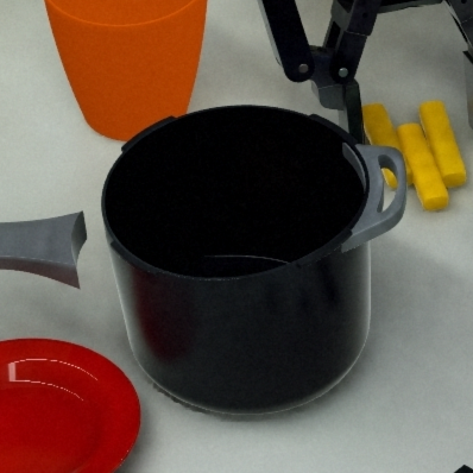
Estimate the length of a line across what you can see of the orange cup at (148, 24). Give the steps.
Physical size ≈ 7.2 cm
Edges: (58, 52), (206, 7)
Size in the image = √((206 - 58)² + (52 - 7)²) = 155 px
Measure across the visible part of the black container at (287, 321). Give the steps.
Physical size ≈ 13.5 cm
Edges: (192, 405), (280, 108)
Size in the image = √((280 - 192)² + (405 - 108)²) = 310 px
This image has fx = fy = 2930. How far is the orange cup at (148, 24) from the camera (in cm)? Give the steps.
Depth = focal length · physical size / size in the image = 2930 · 7.2 / 155 = 136.1 cm
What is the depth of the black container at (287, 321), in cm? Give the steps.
Depth = focal length · physical size / size in the image = 2930 · 13.5 / 310 = 127.6 cm
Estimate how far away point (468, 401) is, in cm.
124.6
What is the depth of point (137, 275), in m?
1.208
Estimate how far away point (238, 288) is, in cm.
118.6
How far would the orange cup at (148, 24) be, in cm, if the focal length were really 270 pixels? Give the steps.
Depth = focal length · physical size / size in the image = 270 · 7.2 / 155 = 12.5 cm
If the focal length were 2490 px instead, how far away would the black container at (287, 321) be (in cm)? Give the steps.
Depth = focal length · physical size / size in the image = 2490 · 13.5 / 310 = 108.4 cm
